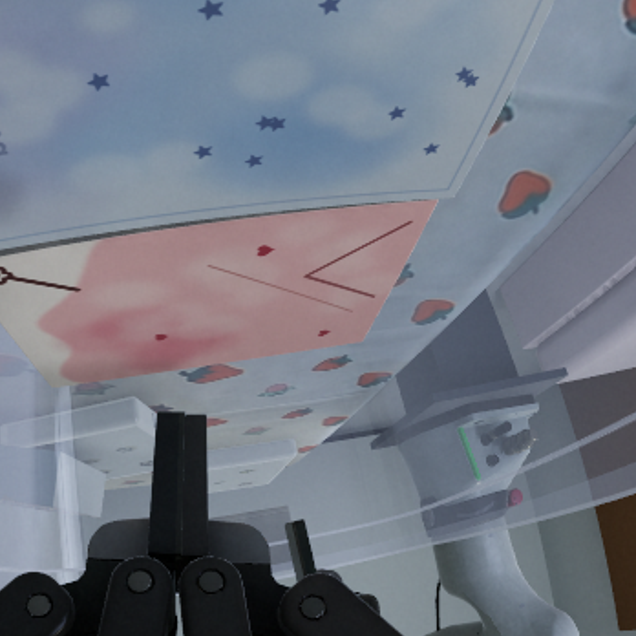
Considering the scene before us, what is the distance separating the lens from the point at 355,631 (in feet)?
0.286

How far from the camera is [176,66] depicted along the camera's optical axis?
0.369ft

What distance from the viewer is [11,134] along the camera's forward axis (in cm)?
11.3

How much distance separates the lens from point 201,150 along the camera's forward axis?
0.139 m

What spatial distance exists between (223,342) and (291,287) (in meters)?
0.052

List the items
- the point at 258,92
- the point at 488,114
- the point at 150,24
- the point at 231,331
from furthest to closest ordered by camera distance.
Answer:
the point at 231,331, the point at 488,114, the point at 258,92, the point at 150,24

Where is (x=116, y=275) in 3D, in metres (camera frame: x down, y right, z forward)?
(-0.015, -0.070, 0.180)

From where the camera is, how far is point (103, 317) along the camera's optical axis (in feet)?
0.668

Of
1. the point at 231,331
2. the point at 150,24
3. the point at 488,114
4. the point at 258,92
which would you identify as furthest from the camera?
the point at 231,331

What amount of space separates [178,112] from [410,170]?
3.07 inches

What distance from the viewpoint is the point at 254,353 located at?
27.4cm

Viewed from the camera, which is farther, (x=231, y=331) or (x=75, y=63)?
(x=231, y=331)

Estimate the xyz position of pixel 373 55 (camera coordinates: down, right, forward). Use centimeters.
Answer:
(-6.4, 1.6, 12.5)

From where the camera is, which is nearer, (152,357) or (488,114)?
(488,114)

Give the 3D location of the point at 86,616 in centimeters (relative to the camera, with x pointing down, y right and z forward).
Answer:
(5.6, -4.0, 8.4)

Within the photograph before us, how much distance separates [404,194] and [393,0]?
78mm

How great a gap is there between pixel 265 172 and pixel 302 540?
0.179 meters

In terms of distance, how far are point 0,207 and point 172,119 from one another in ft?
0.184

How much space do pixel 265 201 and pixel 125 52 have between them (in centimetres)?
7.1

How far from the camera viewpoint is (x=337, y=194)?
17.3 centimetres

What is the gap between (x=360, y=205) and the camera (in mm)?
182

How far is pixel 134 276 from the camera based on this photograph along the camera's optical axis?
18.5 centimetres
